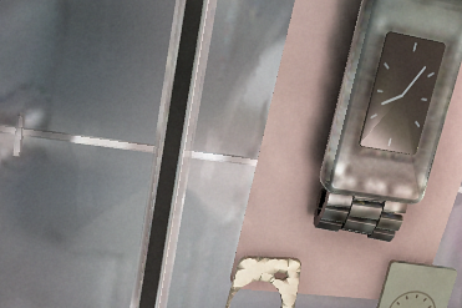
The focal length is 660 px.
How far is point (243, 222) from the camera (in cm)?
15.9
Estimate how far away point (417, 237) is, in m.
0.169
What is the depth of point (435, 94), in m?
0.146
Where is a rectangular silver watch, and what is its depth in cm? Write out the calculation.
Location: (367, 141)
Endpoints: (348, 52), (455, 83)
Apparent span = √((455 − 348)² + (83 − 52)²) = 111 px
Physical span ≈ 2.5 cm
Depth = focal length × physical span / apparent span = 660 × 2.5 / 111 = 14.9 cm
